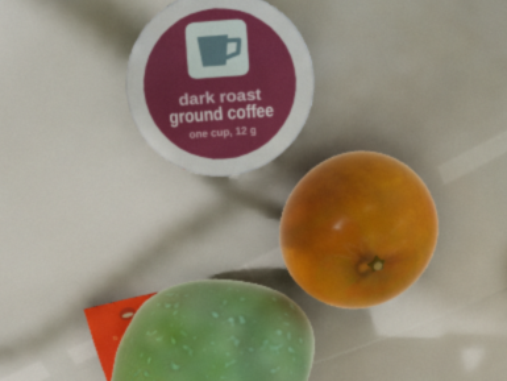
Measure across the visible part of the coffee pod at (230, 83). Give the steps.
True size ≈ 5.0 cm
Opposite edges: (125, 83), (313, 83)
Size in pixels = 313 - 125 = 188 px
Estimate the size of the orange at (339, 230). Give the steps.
True size ≈ 5.0 cm
Opposite edges: (279, 230), (438, 230)
Size in pixels = 438 - 279 = 159 px
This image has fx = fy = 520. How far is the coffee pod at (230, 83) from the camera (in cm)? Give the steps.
Distance from the camera = focal length * true size / size in pixels = 520 * 5.0 / 188 = 13.8 cm
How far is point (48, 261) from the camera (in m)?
0.194
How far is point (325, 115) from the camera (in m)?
0.181
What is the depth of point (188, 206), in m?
0.190
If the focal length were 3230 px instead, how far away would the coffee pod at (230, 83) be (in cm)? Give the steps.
Distance from the camera = focal length * true size / size in pixels = 3230 * 5.0 / 188 = 85.9 cm
